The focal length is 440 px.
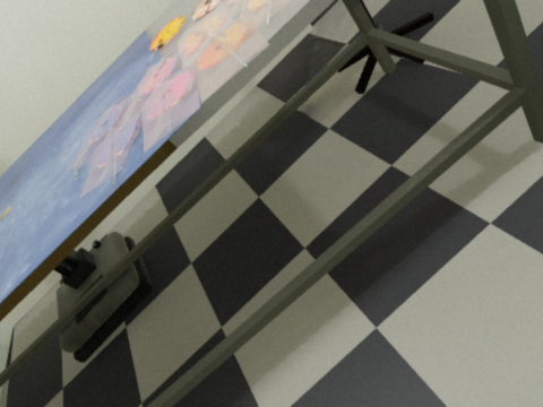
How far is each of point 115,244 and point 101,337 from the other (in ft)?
1.470

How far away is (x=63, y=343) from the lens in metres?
1.891

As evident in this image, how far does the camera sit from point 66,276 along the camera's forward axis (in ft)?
6.702

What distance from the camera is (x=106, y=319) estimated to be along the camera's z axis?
1.945m

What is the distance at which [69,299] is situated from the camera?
2.083 meters

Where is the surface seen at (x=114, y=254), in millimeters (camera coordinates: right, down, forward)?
(-767, 249, 2069)

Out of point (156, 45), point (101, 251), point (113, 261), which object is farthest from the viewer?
point (101, 251)

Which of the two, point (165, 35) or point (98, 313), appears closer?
point (165, 35)

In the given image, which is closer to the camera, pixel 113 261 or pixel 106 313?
pixel 106 313

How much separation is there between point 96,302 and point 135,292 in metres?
0.174

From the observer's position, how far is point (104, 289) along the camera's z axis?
1.922 metres

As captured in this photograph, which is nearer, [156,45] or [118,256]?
[156,45]

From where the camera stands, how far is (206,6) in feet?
3.975

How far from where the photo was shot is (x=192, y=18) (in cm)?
122.2

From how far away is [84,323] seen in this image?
189.3 centimetres

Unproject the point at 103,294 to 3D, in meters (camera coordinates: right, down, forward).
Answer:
(-0.759, 0.408, 1.909)

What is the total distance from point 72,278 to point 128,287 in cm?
36.4

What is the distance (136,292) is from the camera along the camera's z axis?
6.369 feet

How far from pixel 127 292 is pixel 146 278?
0.111 meters

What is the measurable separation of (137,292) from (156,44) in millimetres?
1124

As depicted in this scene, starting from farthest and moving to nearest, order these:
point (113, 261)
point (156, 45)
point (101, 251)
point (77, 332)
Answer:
point (101, 251) > point (113, 261) > point (77, 332) > point (156, 45)

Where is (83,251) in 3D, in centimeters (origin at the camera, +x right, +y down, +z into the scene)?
(-94.8, 24.0, 211.9)

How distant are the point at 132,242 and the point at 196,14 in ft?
4.587
